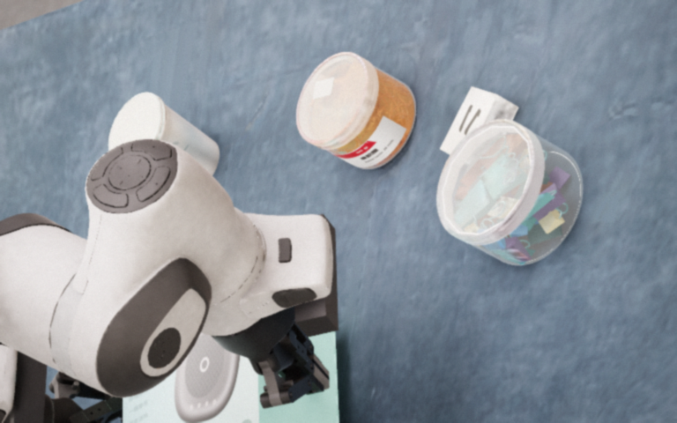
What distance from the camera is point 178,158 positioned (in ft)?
6.09

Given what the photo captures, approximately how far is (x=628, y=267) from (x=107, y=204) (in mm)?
425

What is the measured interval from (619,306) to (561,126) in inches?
7.46

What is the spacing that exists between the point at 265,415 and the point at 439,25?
41.0 centimetres

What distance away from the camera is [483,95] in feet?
7.09

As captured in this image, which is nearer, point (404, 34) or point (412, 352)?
point (412, 352)

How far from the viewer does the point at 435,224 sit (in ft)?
7.18

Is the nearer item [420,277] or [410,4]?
[420,277]

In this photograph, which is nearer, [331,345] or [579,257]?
[579,257]

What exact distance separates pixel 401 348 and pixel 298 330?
13.0 cm

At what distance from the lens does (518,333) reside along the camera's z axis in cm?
207.0

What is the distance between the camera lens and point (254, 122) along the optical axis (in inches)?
95.36

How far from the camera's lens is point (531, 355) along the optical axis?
2051 millimetres

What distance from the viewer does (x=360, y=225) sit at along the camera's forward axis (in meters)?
2.26

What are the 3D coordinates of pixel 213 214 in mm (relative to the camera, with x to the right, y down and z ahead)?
(-90, 2, 1877)

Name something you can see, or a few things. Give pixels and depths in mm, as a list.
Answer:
- clear round jar [554,216]: 2052 mm

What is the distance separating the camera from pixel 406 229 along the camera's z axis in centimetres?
221.3

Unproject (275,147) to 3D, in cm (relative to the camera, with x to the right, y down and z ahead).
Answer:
(-5.8, -5.9, 238.5)
